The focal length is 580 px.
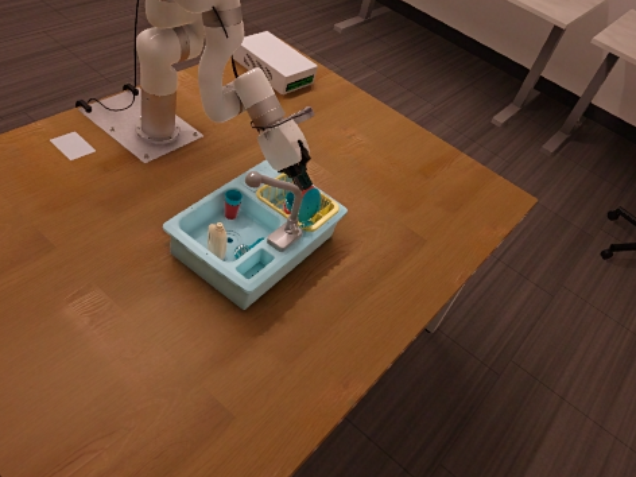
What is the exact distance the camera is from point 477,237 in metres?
1.68

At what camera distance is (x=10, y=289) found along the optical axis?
1.22 metres

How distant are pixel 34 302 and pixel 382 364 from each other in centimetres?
76.1

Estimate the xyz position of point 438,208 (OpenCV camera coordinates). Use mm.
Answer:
(361, -91, 1737)

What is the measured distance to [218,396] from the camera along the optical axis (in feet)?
3.79

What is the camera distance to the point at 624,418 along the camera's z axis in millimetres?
2286

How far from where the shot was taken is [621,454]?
7.107 ft

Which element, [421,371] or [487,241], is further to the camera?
[421,371]

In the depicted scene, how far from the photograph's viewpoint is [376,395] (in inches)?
82.81

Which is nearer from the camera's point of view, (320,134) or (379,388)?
(320,134)

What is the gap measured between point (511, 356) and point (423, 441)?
596 mm

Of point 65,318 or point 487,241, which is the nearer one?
point 65,318

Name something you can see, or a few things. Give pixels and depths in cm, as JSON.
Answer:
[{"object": "yellow dish rack", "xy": [317, 218], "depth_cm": 145.0}, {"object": "light blue toy sink", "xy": [251, 220], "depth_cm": 146.2}, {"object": "cream detergent bottle", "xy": [217, 243], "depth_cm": 130.7}]

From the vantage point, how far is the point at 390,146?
75.06 inches

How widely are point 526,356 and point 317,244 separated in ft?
4.38

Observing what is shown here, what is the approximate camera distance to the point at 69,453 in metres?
1.02

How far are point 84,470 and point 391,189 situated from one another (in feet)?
3.68

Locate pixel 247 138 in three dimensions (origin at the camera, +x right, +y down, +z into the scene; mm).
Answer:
(-216, -307, 1764)
